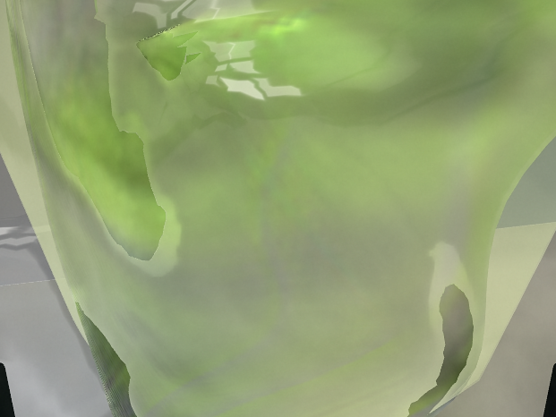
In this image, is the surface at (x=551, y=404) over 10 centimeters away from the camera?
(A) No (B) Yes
B
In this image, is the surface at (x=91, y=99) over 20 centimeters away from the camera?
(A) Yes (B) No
B
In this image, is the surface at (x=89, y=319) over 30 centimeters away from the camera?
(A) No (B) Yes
A
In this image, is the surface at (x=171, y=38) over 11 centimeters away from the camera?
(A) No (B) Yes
A
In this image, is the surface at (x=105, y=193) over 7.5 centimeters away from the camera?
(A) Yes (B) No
A
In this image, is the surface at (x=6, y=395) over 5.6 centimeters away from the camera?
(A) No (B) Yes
B
